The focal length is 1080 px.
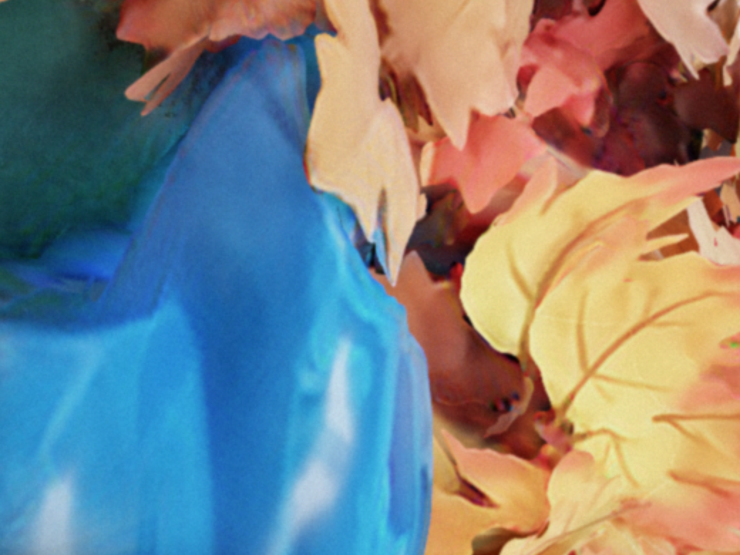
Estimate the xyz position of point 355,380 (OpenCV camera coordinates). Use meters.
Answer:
(-0.003, 0.022, 0.227)

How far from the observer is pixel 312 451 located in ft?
0.73

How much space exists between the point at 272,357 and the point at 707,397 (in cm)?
20.7

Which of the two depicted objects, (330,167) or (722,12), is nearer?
(330,167)

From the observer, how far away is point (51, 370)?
19.8 centimetres

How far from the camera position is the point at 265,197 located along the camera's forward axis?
24.6 cm

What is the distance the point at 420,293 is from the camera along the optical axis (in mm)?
363

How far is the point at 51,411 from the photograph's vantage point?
0.637 feet

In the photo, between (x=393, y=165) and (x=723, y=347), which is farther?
(x=723, y=347)

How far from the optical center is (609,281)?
0.35 meters

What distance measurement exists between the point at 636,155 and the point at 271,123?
295 millimetres

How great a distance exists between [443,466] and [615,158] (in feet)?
0.68

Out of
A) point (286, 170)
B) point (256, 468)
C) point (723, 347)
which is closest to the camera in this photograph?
point (256, 468)

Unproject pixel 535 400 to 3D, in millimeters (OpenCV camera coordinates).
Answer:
(58, 43, 371)

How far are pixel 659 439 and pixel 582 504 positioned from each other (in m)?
0.05

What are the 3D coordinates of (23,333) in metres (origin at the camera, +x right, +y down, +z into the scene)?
(-0.064, 0.010, 0.200)

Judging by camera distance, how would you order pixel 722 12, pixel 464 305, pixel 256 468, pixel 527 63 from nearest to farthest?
pixel 256 468 → pixel 464 305 → pixel 527 63 → pixel 722 12

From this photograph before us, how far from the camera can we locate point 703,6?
516mm

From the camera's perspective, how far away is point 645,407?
37.5 cm

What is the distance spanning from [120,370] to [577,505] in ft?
0.62

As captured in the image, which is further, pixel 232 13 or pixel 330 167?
pixel 232 13

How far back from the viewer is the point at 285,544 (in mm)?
218
